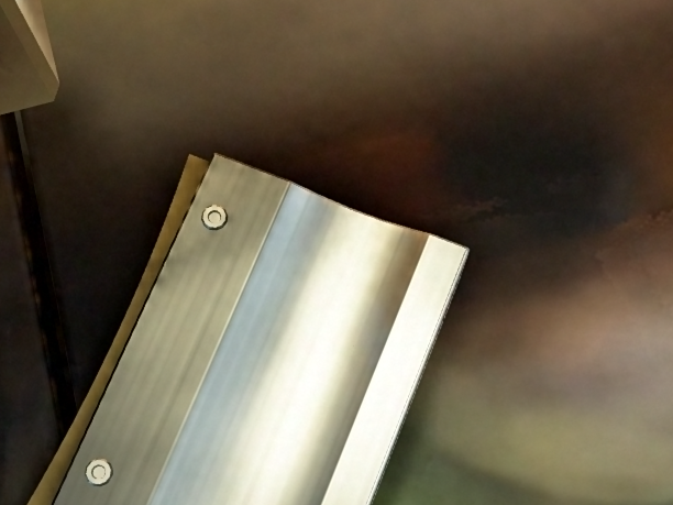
Q: Identify the one closer to the camera: the surface at (191, 19) or the silver metal block at pixel (251, 504).
A: The silver metal block at pixel (251, 504) is in front.
Q: Is the surface at (175, 50) more remote from the camera than the surface at (161, 297)?
A: yes
Q: Compared with the surface at (394, 333), is the surface at (622, 64) farther from the camera?
A: yes
Q: What is the direct line distance between the silver metal block at pixel (251, 504) and the surface at (394, 333)?
A: Best guess: 1.3 inches.
